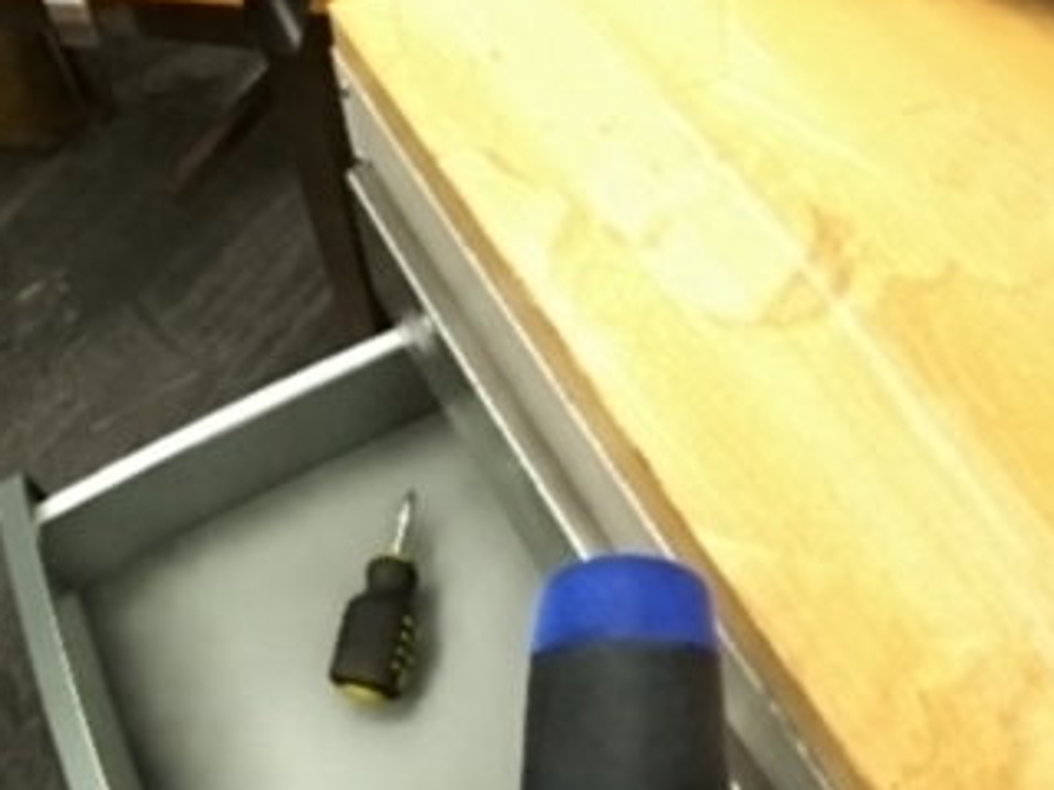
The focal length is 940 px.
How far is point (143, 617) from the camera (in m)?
0.397
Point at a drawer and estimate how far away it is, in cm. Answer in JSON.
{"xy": [475, 383], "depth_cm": 29.1}
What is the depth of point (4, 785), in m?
0.957
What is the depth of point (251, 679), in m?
0.388
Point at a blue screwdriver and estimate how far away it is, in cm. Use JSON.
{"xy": [607, 715], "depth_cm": 13.8}
